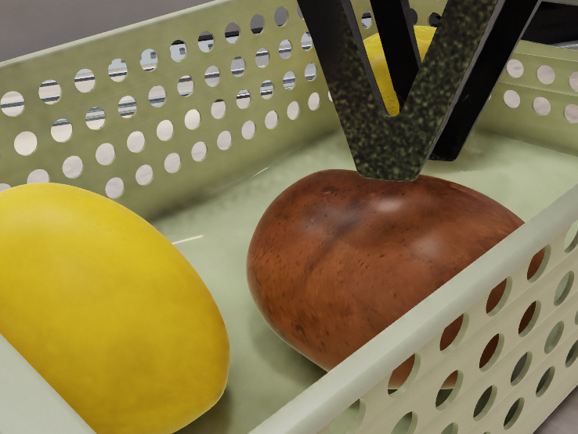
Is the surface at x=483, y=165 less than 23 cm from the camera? No.
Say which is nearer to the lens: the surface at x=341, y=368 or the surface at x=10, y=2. The surface at x=341, y=368.
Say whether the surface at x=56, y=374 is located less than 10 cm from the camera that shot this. No.
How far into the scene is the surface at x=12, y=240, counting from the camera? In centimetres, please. 17.3 cm.
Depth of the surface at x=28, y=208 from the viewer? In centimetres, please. 18.0 cm.
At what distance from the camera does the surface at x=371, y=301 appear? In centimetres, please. 17.9 cm.
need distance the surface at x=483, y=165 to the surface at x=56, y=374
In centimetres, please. 21.9 cm.
